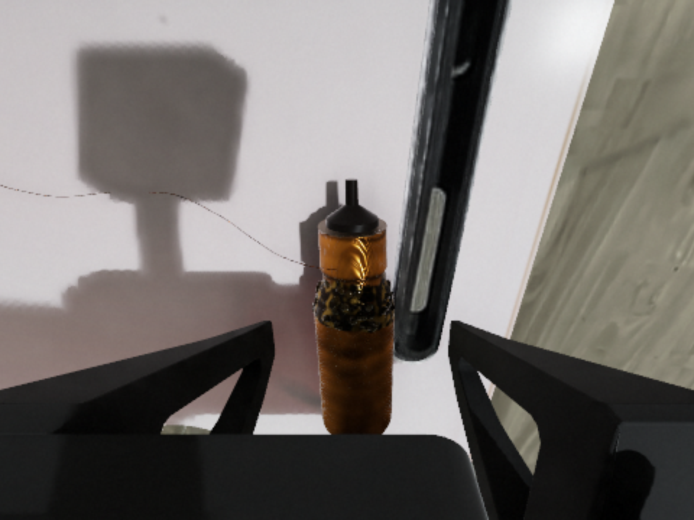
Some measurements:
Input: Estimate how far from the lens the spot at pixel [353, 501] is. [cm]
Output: 3.4
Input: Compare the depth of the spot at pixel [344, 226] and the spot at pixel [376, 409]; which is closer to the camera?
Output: spot at pixel [344, 226]
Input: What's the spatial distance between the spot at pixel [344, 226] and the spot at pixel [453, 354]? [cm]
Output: 5.8
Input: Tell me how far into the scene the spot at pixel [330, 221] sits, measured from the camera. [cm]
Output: 10.5
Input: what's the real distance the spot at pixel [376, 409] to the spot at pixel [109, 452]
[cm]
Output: 9.8
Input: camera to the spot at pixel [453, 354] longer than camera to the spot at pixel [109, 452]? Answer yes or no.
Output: Yes.
